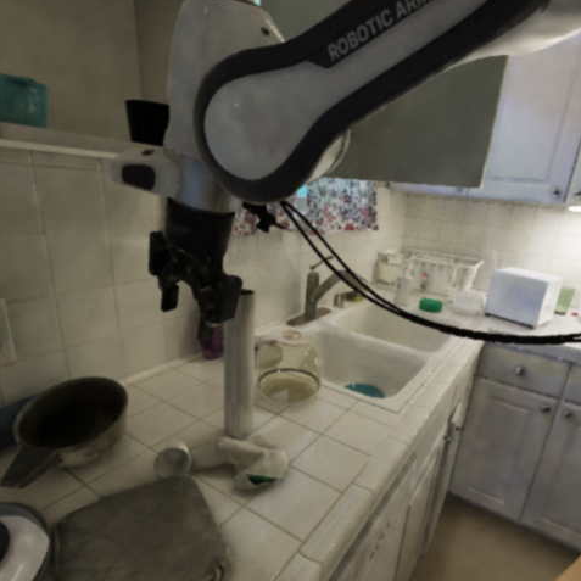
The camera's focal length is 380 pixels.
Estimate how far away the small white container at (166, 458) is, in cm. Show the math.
Real size: about 5.5 cm
Edge pixels: (154, 460), (189, 457)
Size in pixels = sqrt((189 - 154)^2 + (460 - 457)^2) = 35 px
Depth = focal length * real size / size in pixels = 380 * 5.5 / 35 = 59.7 cm
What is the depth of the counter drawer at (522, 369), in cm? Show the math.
Real size: about 15.1 cm
Edge pixels: (518, 387), (527, 351)
Size in pixels = sqrt((527 - 518)^2 + (387 - 351)^2) = 37 px
Depth = focal length * real size / size in pixels = 380 * 15.1 / 37 = 155.1 cm
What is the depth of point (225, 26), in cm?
31.3
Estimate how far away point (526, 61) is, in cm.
147.4
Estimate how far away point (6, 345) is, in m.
0.661
